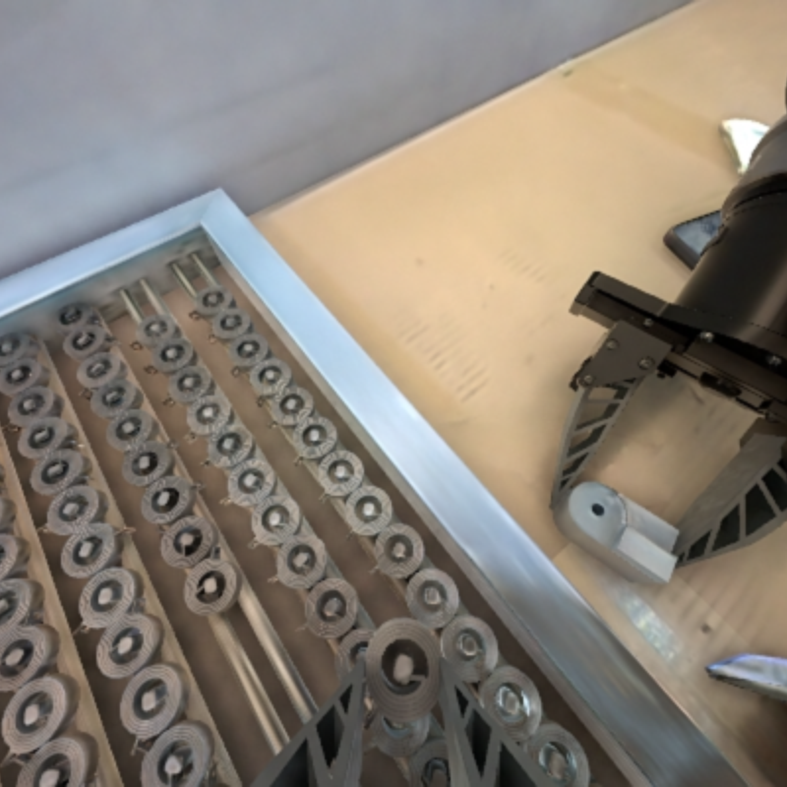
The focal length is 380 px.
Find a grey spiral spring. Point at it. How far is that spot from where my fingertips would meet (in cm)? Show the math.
Where the fingertips would meet: at (402, 682), depth ≈ 10.1 cm
Grey spiral spring: at (388, 681), depth ≈ 10.1 cm
Forward = object depth - fingertip depth = 10.1 - 10.1 = 0.0 cm
Right of the fingertips ≈ -0.4 cm
Down from the fingertips ≈ -0.1 cm
Straight-line distance = sqrt(forward^2 + right^2 + down^2) = sqrt(0.0^2 + (-0.4)^2 + (-0.1)^2) = 0.4 cm
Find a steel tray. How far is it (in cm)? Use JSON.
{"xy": [425, 479], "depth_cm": 16.5}
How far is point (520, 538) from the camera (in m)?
0.155
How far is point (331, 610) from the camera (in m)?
0.151
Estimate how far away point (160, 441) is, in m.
0.190
